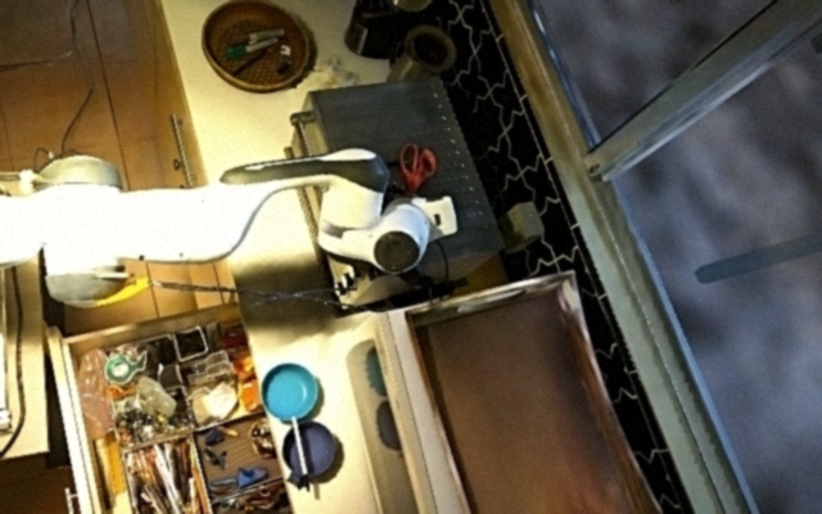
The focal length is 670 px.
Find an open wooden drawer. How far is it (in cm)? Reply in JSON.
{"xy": [62, 356], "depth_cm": 132.6}
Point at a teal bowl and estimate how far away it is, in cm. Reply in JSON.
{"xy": [294, 388], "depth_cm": 140.2}
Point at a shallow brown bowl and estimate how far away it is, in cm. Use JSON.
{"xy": [252, 10], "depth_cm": 164.8}
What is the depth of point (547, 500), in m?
1.181
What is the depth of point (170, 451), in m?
1.456
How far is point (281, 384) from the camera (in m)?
1.396
